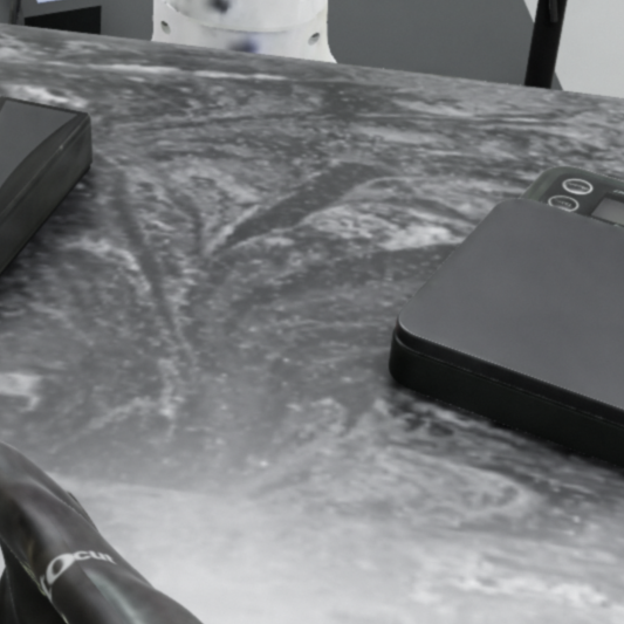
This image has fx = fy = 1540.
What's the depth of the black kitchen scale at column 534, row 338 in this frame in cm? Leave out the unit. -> 60.3
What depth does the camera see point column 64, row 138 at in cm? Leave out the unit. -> 70.7
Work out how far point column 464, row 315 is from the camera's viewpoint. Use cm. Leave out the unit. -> 61.3
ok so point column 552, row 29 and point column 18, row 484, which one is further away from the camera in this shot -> point column 552, row 29
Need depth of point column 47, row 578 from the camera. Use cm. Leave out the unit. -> 32.6
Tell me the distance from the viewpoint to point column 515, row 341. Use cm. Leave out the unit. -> 60.1
